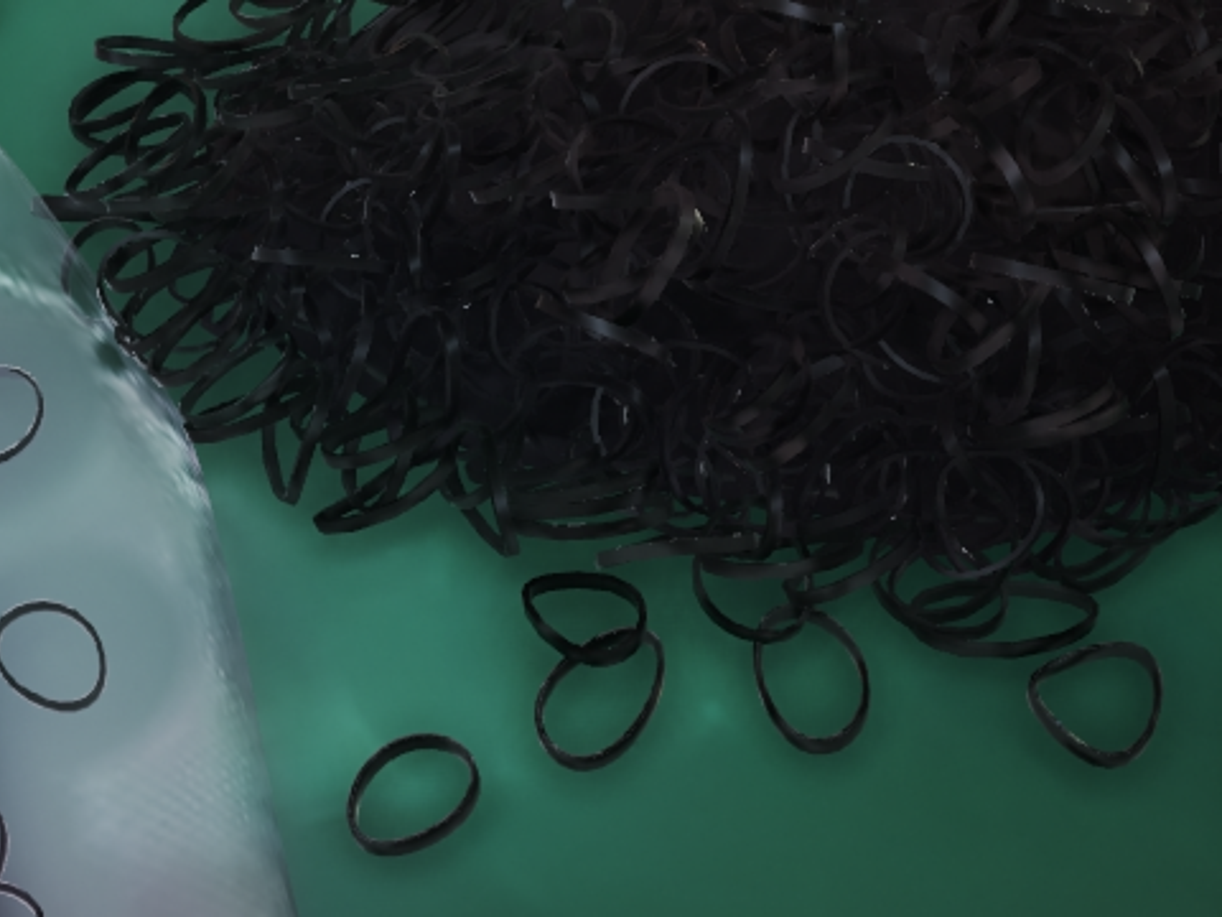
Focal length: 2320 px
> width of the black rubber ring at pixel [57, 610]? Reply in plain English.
Maybe 2.1 centimetres.
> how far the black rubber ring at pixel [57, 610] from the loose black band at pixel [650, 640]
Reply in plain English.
About 12.6 centimetres, straight-line.
